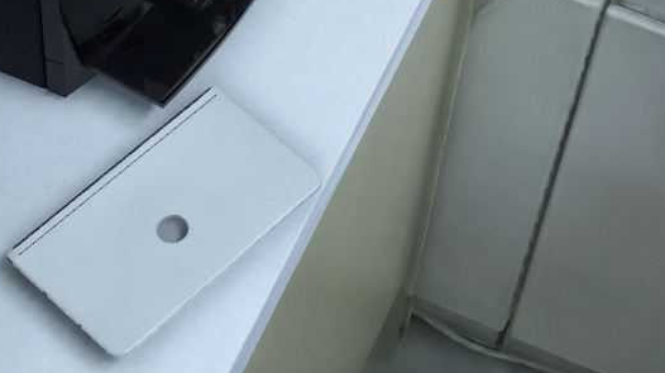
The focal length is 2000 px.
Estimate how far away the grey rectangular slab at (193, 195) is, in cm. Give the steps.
Physical size: about 17.2 cm
Edges: (64, 308), (267, 132)
Apparent size = sqrt((267 - 64)^2 + (308 - 132)^2) = 269 px
Depth = focal length * physical size / apparent size = 2000 * 17.2 / 269 = 127.9 cm
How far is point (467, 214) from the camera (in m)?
1.901
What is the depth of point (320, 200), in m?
1.267
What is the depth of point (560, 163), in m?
1.776
